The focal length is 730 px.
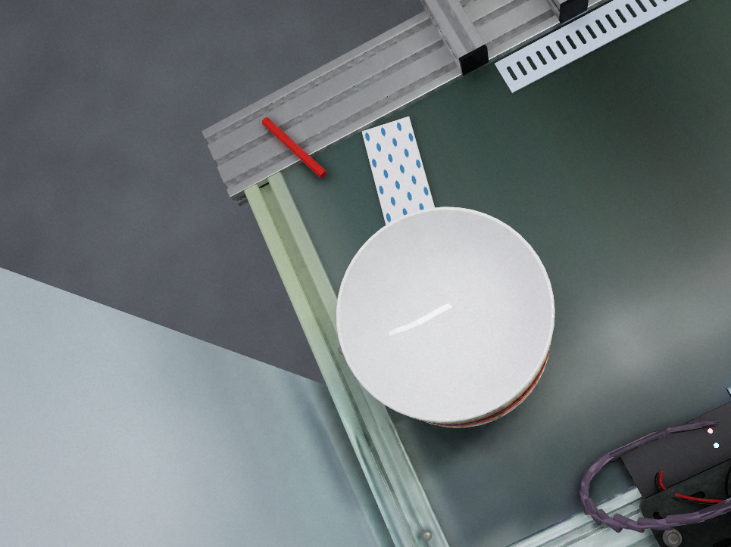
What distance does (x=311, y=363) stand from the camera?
1506 mm

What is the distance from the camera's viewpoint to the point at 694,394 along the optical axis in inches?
25.01

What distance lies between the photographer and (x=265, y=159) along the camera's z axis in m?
0.78

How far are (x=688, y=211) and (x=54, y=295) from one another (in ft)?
1.84

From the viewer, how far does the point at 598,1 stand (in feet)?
2.43

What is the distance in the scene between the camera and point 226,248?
161.4 cm

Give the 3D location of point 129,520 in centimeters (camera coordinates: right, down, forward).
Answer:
(-9.9, 10.4, 30.7)

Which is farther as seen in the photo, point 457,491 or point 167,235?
point 167,235

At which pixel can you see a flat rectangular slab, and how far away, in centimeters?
[400, 141], 75.3 centimeters

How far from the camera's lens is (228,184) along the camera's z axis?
2.594 feet

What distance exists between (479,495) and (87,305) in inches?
16.50

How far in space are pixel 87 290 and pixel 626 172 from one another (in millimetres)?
1319

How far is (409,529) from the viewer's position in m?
0.67

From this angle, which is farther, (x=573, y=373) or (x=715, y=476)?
(x=573, y=373)

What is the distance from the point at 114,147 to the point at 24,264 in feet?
1.14

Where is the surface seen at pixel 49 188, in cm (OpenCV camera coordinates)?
(-76.0, -20.4, 175.7)

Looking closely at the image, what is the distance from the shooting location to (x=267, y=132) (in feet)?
2.59

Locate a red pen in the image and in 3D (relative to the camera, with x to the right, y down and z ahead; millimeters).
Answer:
(299,154), at (-69, -125, 761)

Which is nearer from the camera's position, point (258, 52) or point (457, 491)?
point (457, 491)
